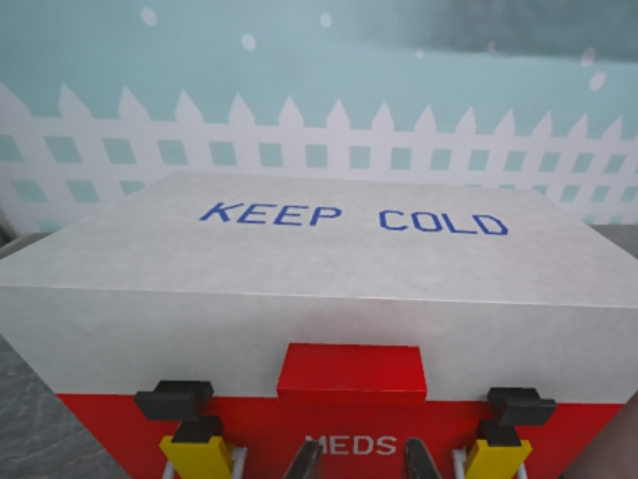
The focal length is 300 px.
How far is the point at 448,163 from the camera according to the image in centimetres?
43.9

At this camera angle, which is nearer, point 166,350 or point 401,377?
point 401,377

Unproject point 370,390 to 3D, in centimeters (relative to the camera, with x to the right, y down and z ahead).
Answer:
(1.6, 4.5, 7.8)

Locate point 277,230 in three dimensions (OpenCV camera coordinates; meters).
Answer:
(-0.013, -0.001, 0.130)

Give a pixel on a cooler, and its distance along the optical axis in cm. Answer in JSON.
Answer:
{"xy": [249, 333], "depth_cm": 9.9}

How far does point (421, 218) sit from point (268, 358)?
0.091 m

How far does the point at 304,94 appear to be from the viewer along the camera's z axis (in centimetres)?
41.5

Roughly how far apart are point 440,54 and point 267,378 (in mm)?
430

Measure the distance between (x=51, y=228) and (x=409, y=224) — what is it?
0.534 meters

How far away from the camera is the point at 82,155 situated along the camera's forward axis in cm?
45.5

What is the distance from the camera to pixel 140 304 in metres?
0.100

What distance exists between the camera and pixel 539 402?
81 mm

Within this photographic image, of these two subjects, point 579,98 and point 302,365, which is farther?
point 579,98

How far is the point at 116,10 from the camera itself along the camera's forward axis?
394 millimetres

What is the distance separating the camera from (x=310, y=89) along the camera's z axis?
0.412 metres

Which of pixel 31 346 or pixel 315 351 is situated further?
pixel 31 346

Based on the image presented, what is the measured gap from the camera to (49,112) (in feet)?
1.430

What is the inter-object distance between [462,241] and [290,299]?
2.95 inches
